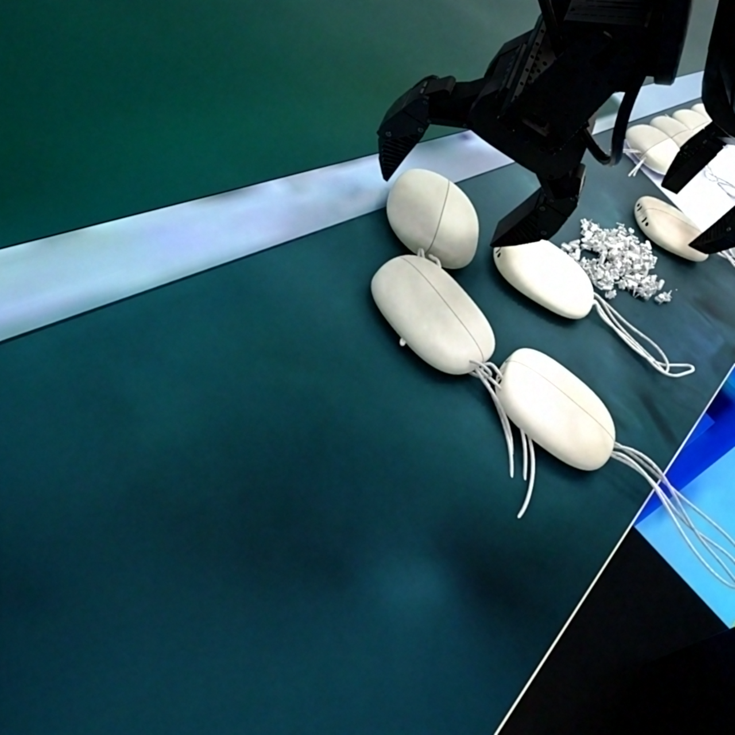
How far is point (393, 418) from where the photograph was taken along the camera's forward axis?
491mm

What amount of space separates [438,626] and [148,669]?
0.161m

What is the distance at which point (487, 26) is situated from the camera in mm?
1026

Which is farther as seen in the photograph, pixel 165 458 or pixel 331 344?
pixel 331 344

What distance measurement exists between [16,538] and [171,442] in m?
0.092

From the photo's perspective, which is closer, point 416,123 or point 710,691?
point 416,123

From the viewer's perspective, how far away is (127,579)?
13.53 inches

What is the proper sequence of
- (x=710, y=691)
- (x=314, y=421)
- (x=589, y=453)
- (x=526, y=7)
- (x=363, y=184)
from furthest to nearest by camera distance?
(x=526, y=7)
(x=710, y=691)
(x=363, y=184)
(x=589, y=453)
(x=314, y=421)

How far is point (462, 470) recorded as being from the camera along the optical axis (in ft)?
1.621

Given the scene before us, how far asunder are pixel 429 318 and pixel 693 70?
1246 mm

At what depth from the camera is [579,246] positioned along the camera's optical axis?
0.739 meters

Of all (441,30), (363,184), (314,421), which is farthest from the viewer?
(441,30)

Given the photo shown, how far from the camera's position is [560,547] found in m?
0.497

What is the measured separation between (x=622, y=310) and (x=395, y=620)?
1.492 feet

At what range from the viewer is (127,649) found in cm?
32.6

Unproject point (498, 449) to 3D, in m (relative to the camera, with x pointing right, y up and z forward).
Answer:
(0.092, -0.058, 0.524)

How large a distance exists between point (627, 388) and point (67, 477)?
48.0cm

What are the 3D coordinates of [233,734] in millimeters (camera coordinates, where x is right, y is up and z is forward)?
(-59, -161, 327)

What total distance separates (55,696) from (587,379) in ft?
1.551

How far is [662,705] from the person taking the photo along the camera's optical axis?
2.968 feet

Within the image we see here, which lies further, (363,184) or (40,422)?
(363,184)

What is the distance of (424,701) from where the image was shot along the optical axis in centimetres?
38.1

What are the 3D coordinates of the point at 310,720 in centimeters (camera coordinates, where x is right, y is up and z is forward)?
(-2.6, -16.5, 34.7)
